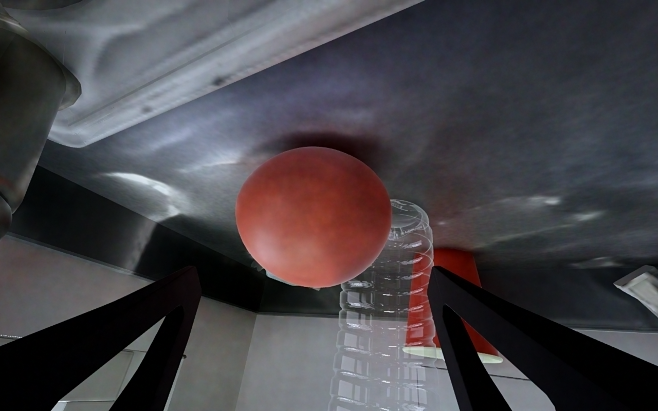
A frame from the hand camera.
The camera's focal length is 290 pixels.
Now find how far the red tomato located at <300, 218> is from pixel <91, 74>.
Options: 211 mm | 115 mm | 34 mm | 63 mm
115 mm
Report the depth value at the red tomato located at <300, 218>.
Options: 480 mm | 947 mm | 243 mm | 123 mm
123 mm
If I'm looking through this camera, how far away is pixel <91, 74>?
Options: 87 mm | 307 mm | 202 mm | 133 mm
133 mm
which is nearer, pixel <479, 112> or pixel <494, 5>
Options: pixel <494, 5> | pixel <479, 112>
pixel <494, 5>
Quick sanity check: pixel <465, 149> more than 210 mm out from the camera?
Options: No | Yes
No
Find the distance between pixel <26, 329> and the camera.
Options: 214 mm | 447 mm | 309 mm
214 mm
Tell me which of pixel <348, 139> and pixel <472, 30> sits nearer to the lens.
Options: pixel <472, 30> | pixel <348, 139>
pixel <472, 30>
